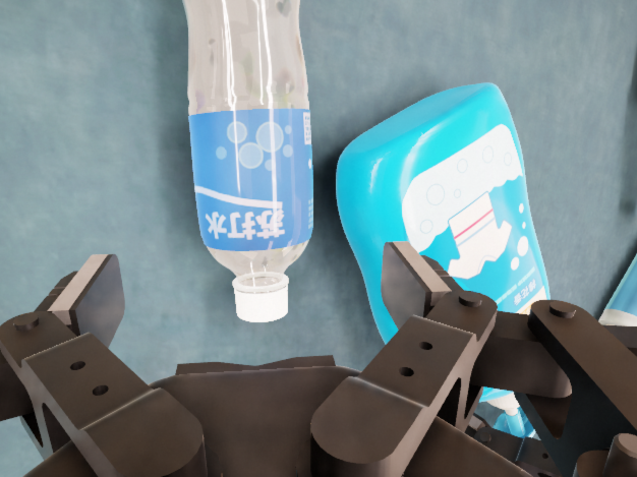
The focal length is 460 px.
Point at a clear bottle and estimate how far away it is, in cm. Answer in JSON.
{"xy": [236, 84], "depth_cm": 21.0}
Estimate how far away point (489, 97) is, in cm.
27.4
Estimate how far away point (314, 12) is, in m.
0.28
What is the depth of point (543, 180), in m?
0.40
